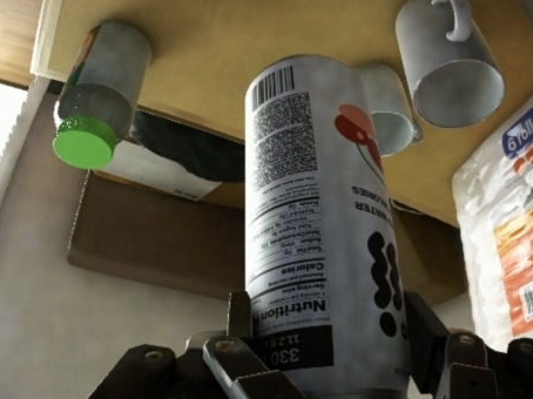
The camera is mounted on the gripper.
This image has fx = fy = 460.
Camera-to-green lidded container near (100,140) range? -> 393 mm.
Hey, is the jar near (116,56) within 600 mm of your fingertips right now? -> Yep.
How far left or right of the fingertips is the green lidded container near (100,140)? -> Left by 160 mm.
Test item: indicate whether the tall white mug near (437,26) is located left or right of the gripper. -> Right.
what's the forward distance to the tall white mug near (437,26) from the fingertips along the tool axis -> 244 mm.
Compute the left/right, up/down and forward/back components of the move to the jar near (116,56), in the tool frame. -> Left by 157 mm, up by 128 mm, forward by 305 mm.
